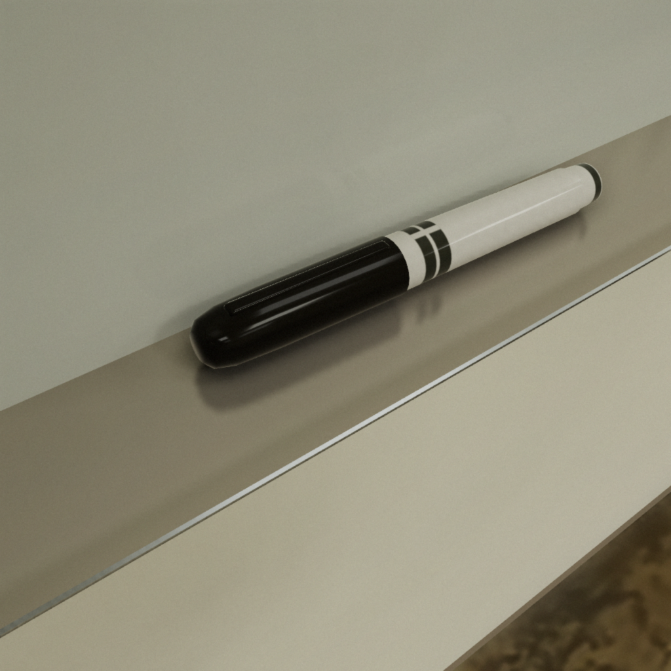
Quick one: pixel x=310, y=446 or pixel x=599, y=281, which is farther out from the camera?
Pixel x=599, y=281 is the farther one.
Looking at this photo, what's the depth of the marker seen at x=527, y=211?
Somewhere near 24.2 centimetres.
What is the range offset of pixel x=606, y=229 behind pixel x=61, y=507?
It's 8.8 centimetres farther away.
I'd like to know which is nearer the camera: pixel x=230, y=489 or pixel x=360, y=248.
Closer: pixel x=230, y=489
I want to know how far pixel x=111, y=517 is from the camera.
It's roughly 17.4 centimetres from the lens.
